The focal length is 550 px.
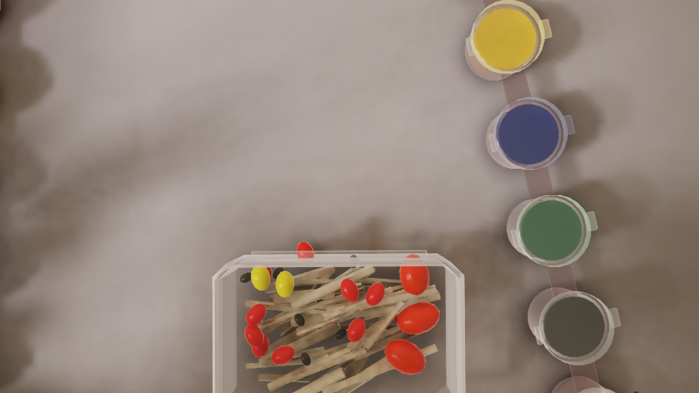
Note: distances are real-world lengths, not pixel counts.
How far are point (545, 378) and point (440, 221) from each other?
66 mm

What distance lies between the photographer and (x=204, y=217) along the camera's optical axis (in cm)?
19.3

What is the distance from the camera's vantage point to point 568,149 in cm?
19.2

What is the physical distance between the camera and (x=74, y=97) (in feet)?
0.64

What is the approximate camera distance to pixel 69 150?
194mm

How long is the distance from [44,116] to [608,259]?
0.20 metres

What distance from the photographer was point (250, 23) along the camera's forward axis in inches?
7.61

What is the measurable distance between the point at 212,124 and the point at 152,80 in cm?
2.6

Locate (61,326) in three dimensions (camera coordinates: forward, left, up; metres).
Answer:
(0.193, 0.101, -0.045)

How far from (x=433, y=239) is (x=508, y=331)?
4.2 centimetres

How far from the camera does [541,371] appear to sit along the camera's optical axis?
19.1 cm

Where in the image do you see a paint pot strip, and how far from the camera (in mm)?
(509,35), 171 mm

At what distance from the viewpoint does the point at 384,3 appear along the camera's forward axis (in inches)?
7.60

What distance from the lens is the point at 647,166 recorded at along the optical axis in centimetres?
19.1

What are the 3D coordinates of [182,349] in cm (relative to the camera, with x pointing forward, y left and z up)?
(19.3, 5.8, -5.4)
